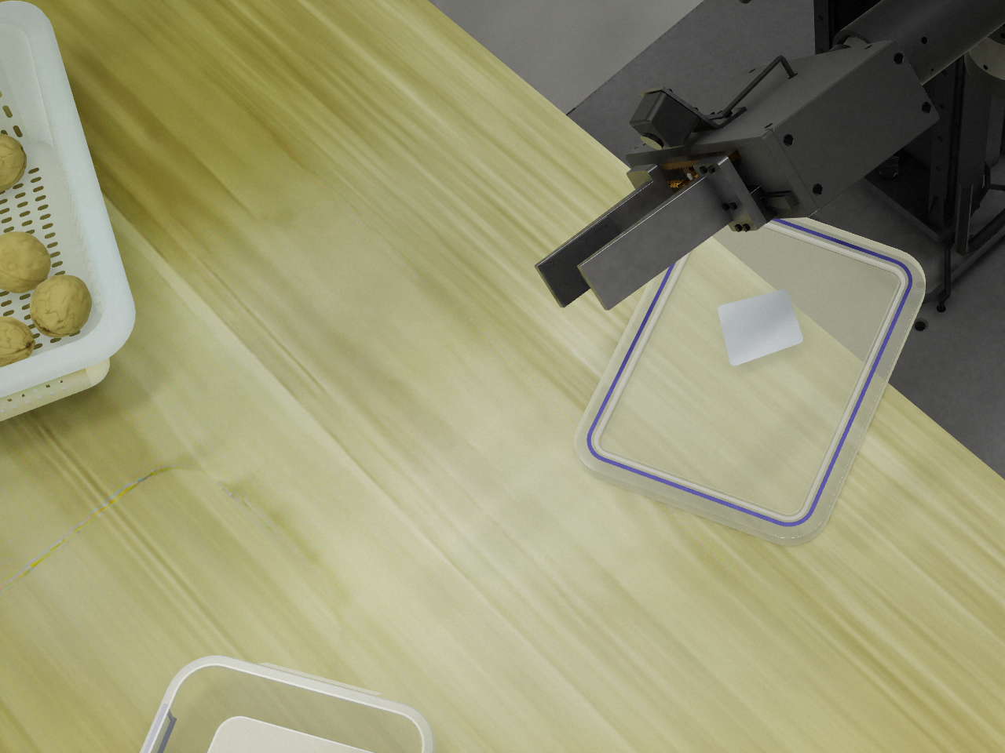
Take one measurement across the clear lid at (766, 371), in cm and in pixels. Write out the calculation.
Real span: about 14.9 cm
Endpoints: (633, 314), (872, 417)
Span in pixels = sqrt((872 - 633)^2 + (417 - 314)^2) = 260 px
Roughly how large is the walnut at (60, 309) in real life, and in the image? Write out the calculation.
Real span: about 3.8 cm
Endpoints: (60, 274), (60, 338)
Span in pixels = 338 - 274 = 64 px
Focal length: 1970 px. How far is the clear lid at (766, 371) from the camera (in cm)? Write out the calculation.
Depth = focal length * real span / span in pixels = 1970 * 14.9 / 260 = 112.9 cm
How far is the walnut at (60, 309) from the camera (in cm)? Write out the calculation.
Depth = focal length * real span / span in pixels = 1970 * 3.8 / 64 = 117.0 cm
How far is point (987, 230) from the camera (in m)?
1.55
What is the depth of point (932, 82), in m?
1.48
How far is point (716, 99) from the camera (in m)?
1.02
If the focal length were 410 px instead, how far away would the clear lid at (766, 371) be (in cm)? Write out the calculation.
Depth = focal length * real span / span in pixels = 410 * 14.9 / 260 = 23.5 cm
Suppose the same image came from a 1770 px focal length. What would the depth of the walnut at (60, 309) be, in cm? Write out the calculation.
Depth = focal length * real span / span in pixels = 1770 * 3.8 / 64 = 105.1 cm
